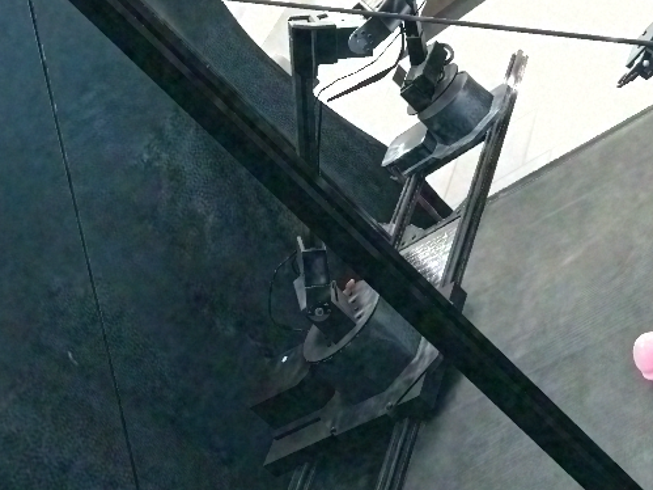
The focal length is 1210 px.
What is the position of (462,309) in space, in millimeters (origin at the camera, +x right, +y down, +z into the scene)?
(161, 76, 1443)

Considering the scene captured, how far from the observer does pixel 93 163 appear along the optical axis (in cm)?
155.9

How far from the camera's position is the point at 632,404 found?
110.4cm

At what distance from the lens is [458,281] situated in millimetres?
1530

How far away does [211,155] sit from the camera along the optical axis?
165.9 centimetres

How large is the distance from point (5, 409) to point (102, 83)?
512mm

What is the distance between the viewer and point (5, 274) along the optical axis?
1.40m

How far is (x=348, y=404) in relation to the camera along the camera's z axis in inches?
56.28

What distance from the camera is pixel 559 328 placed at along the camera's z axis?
1285 millimetres

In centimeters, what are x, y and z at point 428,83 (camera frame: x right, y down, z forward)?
(14.9, -23.6, 175.1)

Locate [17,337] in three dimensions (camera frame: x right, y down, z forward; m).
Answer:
(-0.334, 0.099, 1.319)

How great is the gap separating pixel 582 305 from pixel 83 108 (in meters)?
0.69

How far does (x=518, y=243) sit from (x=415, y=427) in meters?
0.28

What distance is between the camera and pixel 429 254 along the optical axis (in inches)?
65.68

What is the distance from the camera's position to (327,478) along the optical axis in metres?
1.44

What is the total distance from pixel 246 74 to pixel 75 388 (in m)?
0.73
